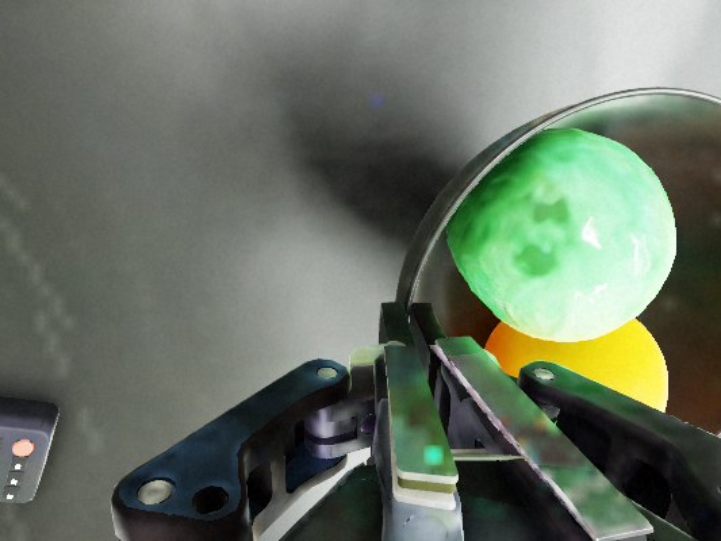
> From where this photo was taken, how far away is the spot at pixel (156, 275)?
About 26 centimetres
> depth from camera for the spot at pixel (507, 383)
About 11 centimetres
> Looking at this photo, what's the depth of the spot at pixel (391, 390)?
About 10 centimetres
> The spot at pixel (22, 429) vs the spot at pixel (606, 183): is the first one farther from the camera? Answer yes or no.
Yes
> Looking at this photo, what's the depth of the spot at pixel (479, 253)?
About 17 centimetres
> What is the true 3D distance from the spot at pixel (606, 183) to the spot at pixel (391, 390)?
About 11 centimetres
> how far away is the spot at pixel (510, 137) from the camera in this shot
About 17 centimetres
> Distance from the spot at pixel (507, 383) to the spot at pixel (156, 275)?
About 20 centimetres
